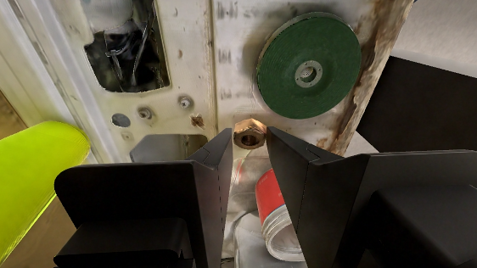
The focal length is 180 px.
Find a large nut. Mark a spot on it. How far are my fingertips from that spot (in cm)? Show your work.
Where the fingertips would meet: at (246, 135), depth ≈ 11.1 cm
Large nut: at (245, 128), depth ≈ 10.2 cm
Ahead = object depth − fingertip depth = 10.2 − 11.1 = -0.9 cm
Right of the fingertips ≈ -0.1 cm
Down from the fingertips ≈ -0.5 cm
Total distance = √(ahead² + right² + down²) = √((-0.9)² + (-0.1)² + (-0.5)²) = 1.0 cm
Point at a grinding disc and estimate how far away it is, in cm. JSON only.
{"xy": [279, 29], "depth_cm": 15.3}
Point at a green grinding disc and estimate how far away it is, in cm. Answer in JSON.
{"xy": [284, 69], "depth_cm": 16.7}
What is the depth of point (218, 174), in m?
0.061
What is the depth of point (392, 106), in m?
0.276
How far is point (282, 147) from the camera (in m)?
0.082
